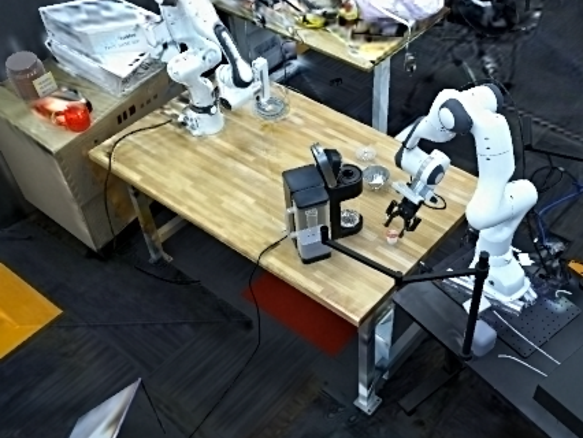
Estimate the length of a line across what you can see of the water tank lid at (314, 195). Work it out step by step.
True span ≈ 12.0 cm
Edges: (294, 201), (327, 192)
Apparent span = √((327 - 294)² + (201 - 192)²) = 34 px
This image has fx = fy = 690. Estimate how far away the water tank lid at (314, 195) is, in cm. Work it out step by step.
Depth = focal length × true span / apparent span = 690 × 12.0 / 34 = 243.5 cm
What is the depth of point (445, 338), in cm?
238.6
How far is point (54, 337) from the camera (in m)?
3.34
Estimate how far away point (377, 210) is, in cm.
282.3
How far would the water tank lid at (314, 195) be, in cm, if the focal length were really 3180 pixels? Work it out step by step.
Depth = focal length × true span / apparent span = 3180 × 12.0 / 34 = 1122.4 cm
